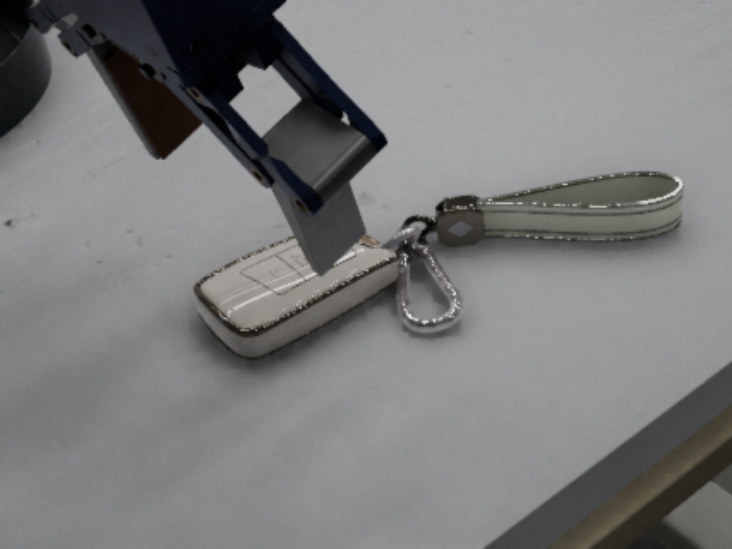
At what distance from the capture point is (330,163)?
0.430 meters

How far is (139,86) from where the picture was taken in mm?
510

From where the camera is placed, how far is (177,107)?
52.8 centimetres

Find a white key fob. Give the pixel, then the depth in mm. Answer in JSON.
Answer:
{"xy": [246, 307], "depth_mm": 531}

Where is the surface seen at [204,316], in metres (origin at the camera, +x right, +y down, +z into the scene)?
(-0.058, 0.015, 0.545)

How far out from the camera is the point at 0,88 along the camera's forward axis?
25.73 inches

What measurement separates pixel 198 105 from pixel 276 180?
3.1cm

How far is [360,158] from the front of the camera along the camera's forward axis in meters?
0.433

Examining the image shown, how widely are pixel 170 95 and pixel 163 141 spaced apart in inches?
0.71

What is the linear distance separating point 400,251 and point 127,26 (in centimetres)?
17.7

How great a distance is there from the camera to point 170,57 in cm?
40.1

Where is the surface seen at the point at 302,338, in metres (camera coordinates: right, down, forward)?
(-0.022, 0.023, 0.534)

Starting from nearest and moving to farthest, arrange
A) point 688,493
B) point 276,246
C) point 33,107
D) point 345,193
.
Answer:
point 345,193 → point 688,493 → point 276,246 → point 33,107

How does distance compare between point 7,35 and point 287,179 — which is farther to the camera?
point 7,35

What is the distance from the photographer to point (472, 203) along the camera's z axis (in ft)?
1.836

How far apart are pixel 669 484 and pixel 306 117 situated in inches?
6.75

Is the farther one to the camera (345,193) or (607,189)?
(607,189)

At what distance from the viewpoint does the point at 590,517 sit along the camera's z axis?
488 millimetres
